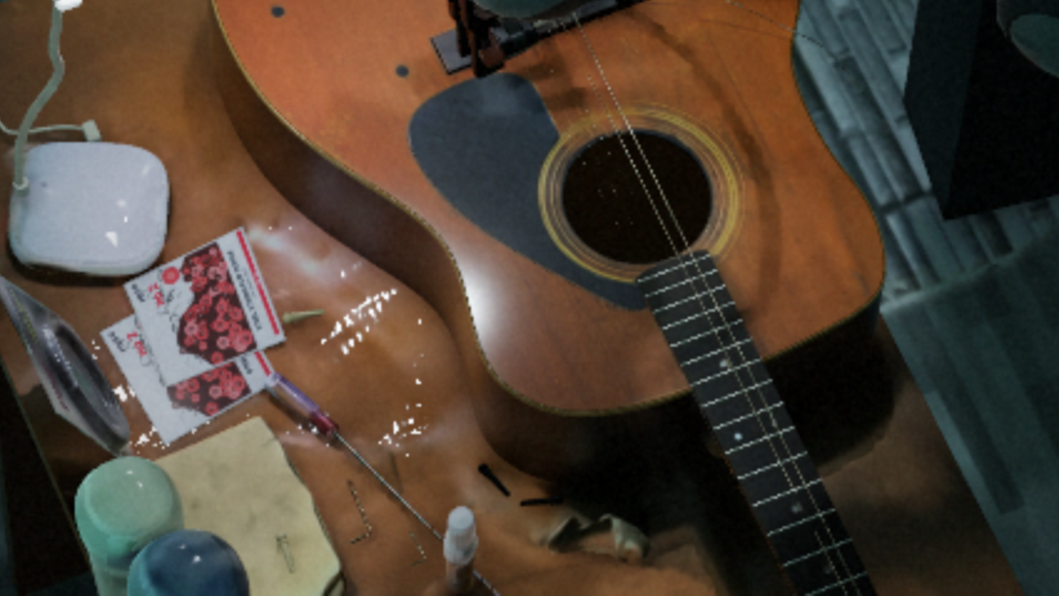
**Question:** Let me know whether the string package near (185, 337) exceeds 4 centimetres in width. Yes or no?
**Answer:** yes

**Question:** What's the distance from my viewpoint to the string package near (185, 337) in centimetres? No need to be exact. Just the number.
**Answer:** 430

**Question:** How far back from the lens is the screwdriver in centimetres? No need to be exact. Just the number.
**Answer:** 427

